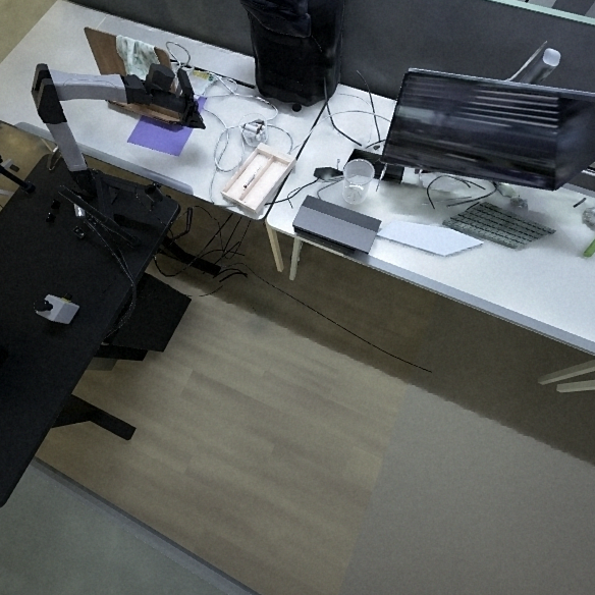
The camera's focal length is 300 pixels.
Question: Work out how far the keyboard at (493, 223) is from the camera's viewpoint. (in centimetres) Just the number.
Answer: 109

Question: Is the brown wooden board at (107, 66) in excess of 50 cm from the lens? (yes/no)
Answer: Yes.

Question: hey which is further back, the monitor at (470, 116) or the light wooden tray at (271, 177)
Answer: light wooden tray

Question: Say which is more distant from the camera: the dark grey box at (347, 229) or the spot at pixel (324, 257).
Answer: spot at pixel (324, 257)

Question: Is the black backpack at (308, 25) less than 50 cm from the camera? (yes/no)
Answer: No.

Question: Can you tell how far the spot at pixel (144, 141) is from the camera (centimetres)? Just the number.
Answer: 133

